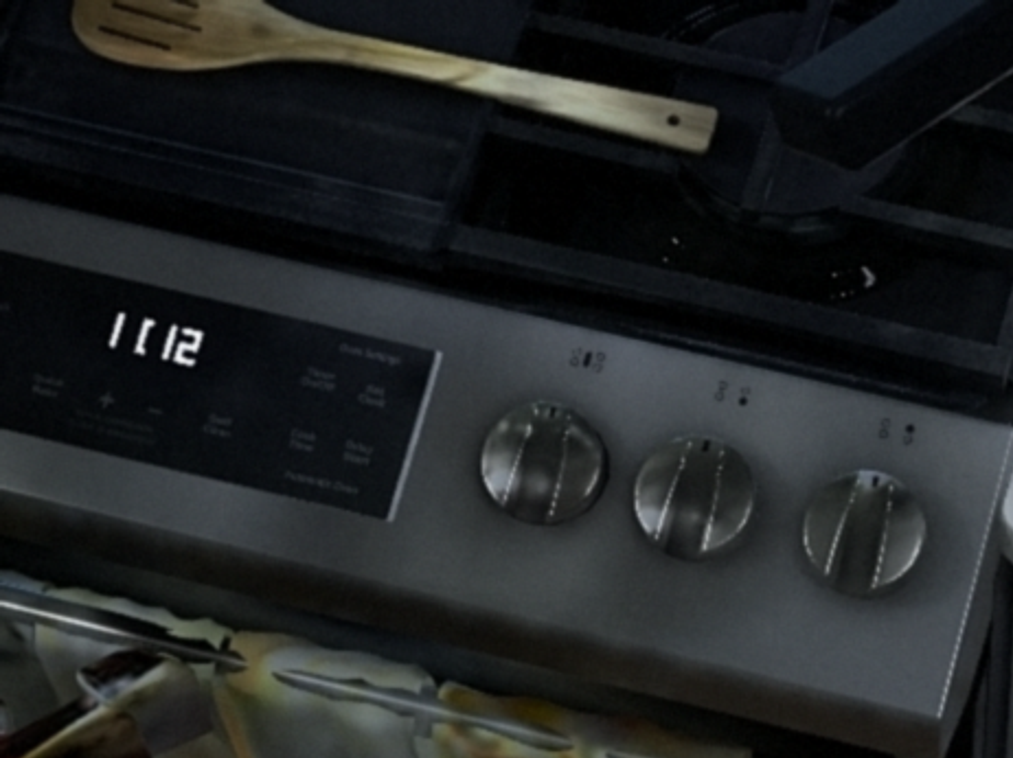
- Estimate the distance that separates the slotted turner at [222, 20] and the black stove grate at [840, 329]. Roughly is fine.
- 0.3m
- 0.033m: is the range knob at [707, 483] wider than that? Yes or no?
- yes
